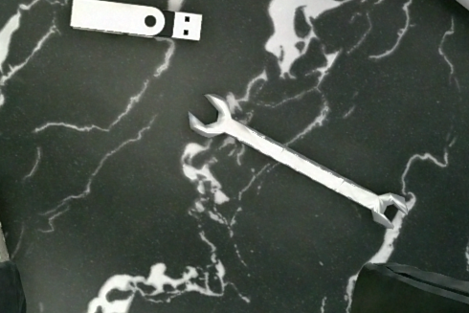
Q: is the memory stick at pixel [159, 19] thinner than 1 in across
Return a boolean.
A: true
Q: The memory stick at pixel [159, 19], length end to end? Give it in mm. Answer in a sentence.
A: The span of the memory stick at pixel [159, 19] along its longest direction is 57 mm.
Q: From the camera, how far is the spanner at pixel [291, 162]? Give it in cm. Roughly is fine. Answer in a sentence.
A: The distance between the lens and the spanner at pixel [291, 162] is 32 cm.
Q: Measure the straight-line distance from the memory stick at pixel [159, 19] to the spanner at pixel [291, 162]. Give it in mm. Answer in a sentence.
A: The estimated distance from the spanner at pixel [291, 162] to the memory stick at pixel [159, 19] is 88 mm.
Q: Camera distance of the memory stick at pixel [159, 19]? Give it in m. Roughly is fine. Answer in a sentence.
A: The memory stick at pixel [159, 19] appears at a camera distance of 0.31 m.
